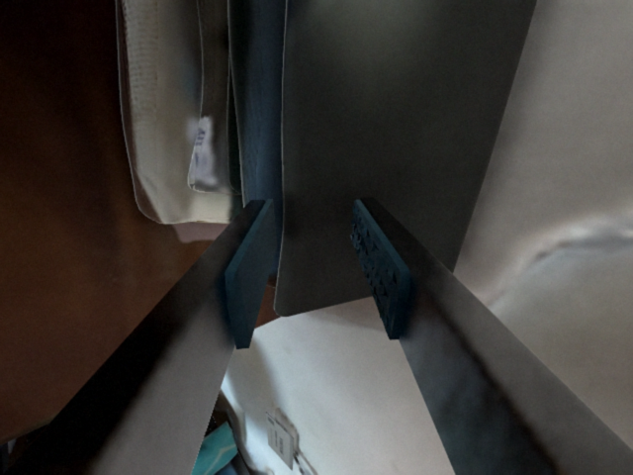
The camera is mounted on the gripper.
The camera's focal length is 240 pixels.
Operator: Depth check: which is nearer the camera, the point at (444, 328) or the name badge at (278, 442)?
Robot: The point at (444, 328)
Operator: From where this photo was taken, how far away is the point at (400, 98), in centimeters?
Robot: 10.7 centimeters
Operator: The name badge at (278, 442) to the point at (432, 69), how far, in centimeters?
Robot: 63.4 centimeters
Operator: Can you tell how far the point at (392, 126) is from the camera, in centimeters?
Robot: 11.0 centimeters
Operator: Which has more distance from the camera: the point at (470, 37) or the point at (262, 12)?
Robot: The point at (470, 37)
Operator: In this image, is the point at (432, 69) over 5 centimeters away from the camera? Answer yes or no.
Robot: Yes
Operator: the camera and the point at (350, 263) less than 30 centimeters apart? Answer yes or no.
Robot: Yes
